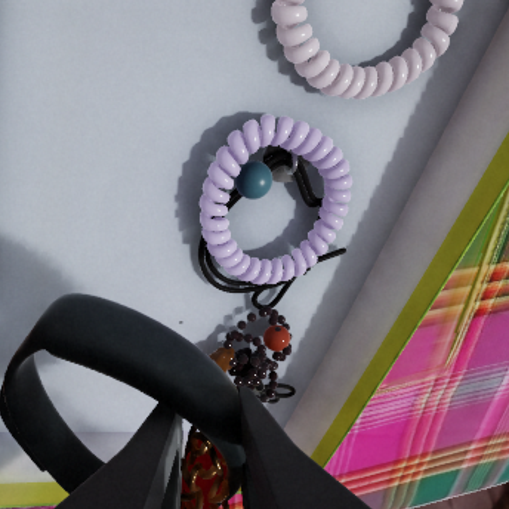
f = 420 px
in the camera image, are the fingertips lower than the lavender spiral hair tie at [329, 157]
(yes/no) Yes.
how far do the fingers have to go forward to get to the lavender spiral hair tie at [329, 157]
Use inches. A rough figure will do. Estimated 2 inches.
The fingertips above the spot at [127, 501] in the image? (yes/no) Yes.
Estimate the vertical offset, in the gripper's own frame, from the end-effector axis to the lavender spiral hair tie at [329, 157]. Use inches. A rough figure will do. It's 2 inches up in the gripper's frame.
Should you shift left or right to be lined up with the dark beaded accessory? Right.
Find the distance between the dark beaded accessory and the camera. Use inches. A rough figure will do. 7 inches from the camera.
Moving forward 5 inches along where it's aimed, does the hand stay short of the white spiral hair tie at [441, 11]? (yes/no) no
